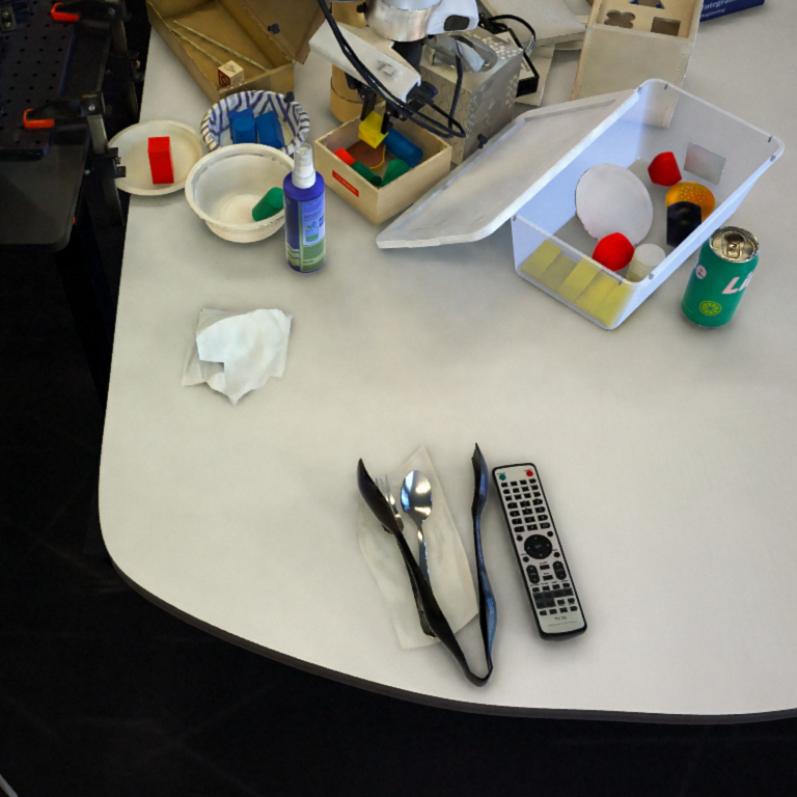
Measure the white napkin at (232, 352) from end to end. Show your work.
Physical size: about 12.2 cm
Edge pixels: (189, 344), (285, 362)
Size in the image = sqrt((285 - 189)^2 + (362 - 344)^2) = 98 px
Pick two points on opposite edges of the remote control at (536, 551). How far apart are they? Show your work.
Physical size: about 5.1 cm
Edge pixels: (515, 558), (561, 544)
Size in the image = sqrt((561 - 515)^2 + (558 - 544)^2) = 48 px
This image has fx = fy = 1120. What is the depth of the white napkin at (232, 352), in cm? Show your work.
Depth = focal length * physical size / size in the image = 1120 * 12.2 / 98 = 139.4 cm
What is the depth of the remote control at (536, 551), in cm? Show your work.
Depth = focal length * physical size / size in the image = 1120 * 5.1 / 48 = 119.0 cm
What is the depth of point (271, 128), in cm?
154.7
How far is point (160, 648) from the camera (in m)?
1.95
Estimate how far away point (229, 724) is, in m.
1.86
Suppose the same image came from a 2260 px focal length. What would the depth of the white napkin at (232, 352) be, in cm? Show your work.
Depth = focal length * physical size / size in the image = 2260 * 12.2 / 98 = 281.3 cm
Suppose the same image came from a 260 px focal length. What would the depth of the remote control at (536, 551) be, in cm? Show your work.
Depth = focal length * physical size / size in the image = 260 * 5.1 / 48 = 27.6 cm
